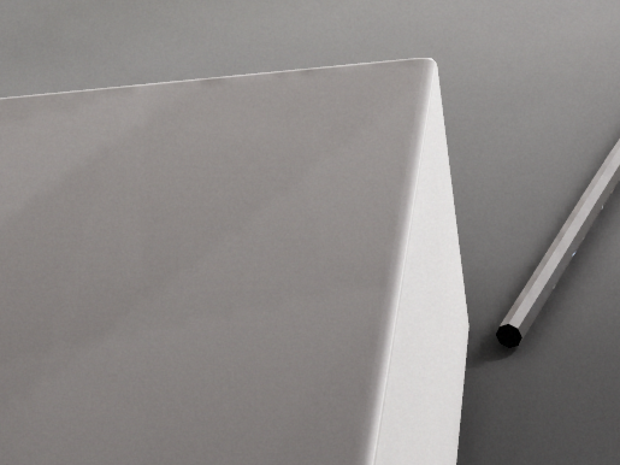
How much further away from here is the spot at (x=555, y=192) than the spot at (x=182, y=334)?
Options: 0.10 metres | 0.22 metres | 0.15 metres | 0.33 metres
0.22 metres
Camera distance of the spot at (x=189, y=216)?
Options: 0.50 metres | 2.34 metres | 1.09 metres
0.50 metres
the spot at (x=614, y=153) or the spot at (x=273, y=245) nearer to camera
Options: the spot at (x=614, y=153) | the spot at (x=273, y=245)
the spot at (x=273, y=245)
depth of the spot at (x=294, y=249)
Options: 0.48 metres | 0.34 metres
0.48 metres
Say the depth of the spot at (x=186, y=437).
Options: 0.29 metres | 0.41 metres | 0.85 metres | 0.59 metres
0.41 metres
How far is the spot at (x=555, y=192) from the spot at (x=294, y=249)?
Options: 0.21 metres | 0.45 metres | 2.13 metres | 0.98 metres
0.21 metres
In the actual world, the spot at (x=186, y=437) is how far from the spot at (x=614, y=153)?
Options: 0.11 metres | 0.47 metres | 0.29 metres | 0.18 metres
0.29 metres
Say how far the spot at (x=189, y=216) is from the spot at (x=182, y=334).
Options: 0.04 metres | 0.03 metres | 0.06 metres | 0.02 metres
0.06 metres
